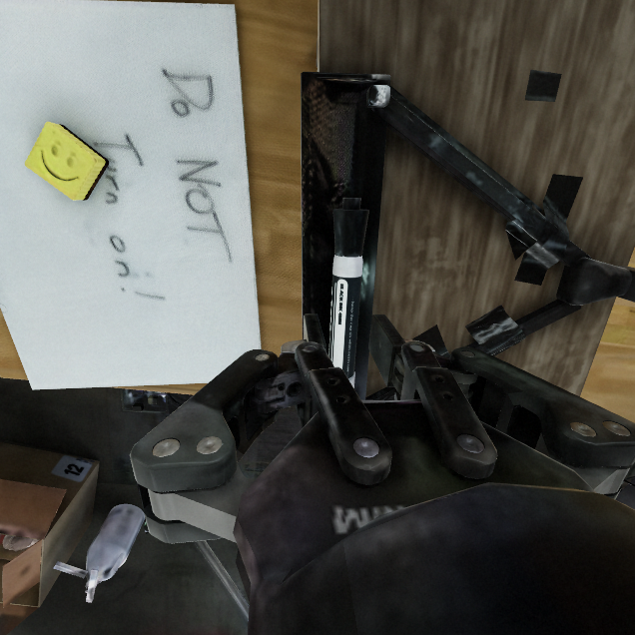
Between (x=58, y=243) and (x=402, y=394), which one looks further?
(x=58, y=243)

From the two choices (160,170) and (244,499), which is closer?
(244,499)

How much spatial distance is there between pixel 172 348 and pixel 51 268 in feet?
0.52

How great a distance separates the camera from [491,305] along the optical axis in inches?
8.27

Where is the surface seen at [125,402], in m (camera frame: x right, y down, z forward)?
(-0.765, 0.339, 1.290)

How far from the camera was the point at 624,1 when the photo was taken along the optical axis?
15.6cm

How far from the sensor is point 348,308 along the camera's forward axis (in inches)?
7.19

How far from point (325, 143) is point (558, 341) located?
202 mm

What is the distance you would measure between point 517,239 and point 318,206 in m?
0.12

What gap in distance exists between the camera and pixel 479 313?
8.33 inches

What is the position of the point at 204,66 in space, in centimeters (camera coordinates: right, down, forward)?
(-10.8, -23.9, 31.0)

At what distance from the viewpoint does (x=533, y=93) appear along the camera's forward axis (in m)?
0.17

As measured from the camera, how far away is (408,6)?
0.15 meters

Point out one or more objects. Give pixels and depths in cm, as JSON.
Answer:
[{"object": "marker pen", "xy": [341, 353], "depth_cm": 19.3}, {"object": "translucent container", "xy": [108, 551], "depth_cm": 132.8}, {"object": "yellow smiley face block", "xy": [74, 164], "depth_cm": 31.4}]

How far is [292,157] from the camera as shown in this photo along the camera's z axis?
1.141 feet

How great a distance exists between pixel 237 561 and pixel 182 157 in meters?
0.36

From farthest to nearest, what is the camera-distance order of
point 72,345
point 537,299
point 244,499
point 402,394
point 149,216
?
1. point 72,345
2. point 149,216
3. point 537,299
4. point 402,394
5. point 244,499

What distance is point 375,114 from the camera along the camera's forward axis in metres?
0.16
